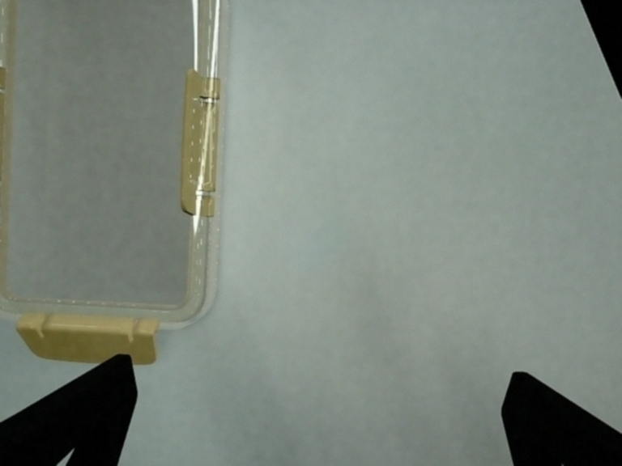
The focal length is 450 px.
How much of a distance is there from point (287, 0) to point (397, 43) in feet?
0.191

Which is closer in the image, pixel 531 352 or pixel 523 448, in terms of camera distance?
pixel 523 448

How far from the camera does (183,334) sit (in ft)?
0.738

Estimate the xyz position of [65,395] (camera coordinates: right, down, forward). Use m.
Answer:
(-0.046, 0.030, 0.083)

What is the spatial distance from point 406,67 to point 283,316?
13.8cm

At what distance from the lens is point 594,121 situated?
0.220 m

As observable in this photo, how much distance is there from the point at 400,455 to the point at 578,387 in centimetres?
9.5

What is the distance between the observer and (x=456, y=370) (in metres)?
0.223

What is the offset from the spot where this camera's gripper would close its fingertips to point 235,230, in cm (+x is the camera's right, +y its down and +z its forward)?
(-4.0, -3.8, 11.6)

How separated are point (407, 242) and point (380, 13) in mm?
114

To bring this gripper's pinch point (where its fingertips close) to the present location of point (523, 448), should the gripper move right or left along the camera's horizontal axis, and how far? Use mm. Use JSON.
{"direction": "right", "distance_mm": 44}

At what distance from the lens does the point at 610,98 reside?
0.220m

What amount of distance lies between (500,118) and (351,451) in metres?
0.182

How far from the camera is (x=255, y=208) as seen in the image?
0.223 metres

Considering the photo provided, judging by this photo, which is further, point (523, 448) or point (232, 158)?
point (232, 158)

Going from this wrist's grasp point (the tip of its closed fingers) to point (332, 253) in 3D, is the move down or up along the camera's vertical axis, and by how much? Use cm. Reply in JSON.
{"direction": "up", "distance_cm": 2.6}

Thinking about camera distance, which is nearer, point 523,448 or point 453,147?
point 523,448

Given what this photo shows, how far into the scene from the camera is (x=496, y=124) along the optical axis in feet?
0.724

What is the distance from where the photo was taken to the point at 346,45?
0.221 m

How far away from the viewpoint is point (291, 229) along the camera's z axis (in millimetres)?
223

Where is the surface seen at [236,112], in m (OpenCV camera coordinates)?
(-0.037, -0.060, 0.222)

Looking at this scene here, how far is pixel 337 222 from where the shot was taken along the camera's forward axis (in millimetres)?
223

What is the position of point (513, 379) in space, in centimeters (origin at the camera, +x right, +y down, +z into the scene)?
(4.7, 3.4, 10.4)

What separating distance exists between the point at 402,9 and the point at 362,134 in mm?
65

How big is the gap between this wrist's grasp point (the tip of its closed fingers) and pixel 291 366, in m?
0.121
